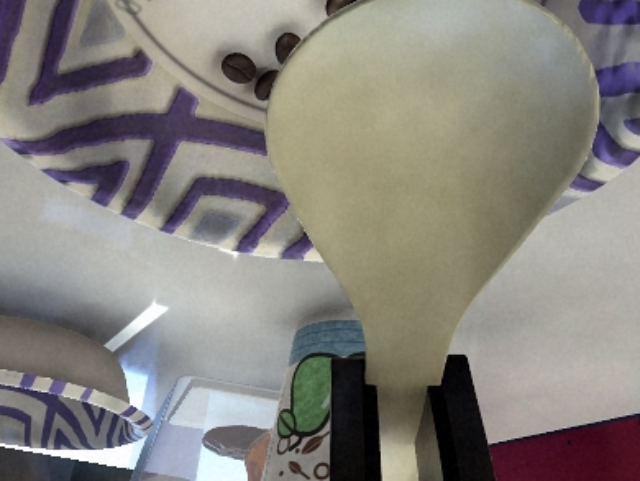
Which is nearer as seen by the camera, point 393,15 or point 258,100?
point 393,15

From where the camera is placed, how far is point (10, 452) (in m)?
1.13

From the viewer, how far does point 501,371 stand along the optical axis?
35.1 cm

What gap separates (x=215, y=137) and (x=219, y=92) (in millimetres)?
12

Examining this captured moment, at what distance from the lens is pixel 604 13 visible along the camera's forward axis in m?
0.12

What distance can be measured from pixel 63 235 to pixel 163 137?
11.1 centimetres

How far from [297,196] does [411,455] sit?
0.07 meters

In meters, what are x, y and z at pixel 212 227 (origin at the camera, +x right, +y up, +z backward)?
(-0.029, 0.004, -0.169)

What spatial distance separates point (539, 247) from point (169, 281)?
157 mm

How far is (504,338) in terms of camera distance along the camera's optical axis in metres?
0.31

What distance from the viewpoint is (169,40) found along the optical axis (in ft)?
0.51

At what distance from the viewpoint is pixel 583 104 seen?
6.4 cm

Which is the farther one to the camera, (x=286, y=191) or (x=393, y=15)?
(x=286, y=191)

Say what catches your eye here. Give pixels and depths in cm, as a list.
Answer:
- beige utensil (493, 79): 6.7 cm
- patterned paper bowl (51, 407): 40.1 cm

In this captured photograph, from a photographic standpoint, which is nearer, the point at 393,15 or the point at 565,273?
the point at 393,15

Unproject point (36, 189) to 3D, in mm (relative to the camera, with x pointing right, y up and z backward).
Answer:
(-101, 18, -223)

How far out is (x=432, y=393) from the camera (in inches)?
3.87

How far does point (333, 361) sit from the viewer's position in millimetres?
104
